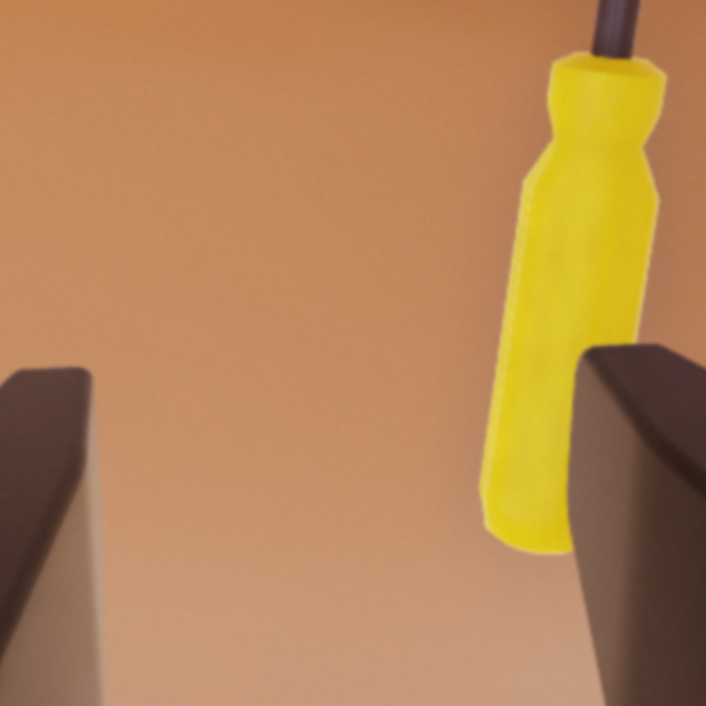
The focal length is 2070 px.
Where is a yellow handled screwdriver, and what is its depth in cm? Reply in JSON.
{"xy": [603, 155], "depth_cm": 16.8}
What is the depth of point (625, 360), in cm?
10.3
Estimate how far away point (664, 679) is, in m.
0.094
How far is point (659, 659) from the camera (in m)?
0.094
